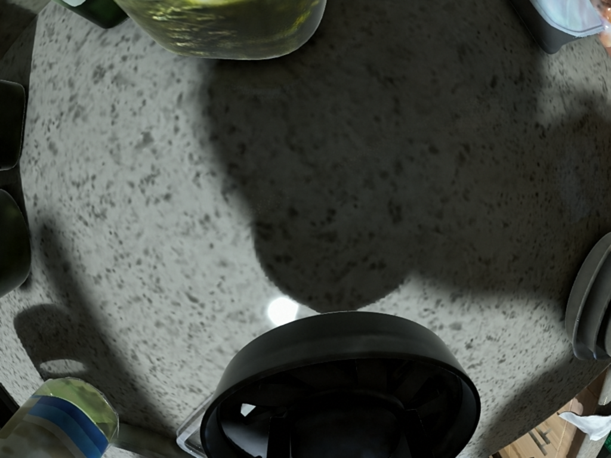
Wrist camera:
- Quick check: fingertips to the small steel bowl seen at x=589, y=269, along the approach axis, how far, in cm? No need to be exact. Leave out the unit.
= 8
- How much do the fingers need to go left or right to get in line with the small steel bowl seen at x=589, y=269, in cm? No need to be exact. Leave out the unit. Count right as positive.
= +22
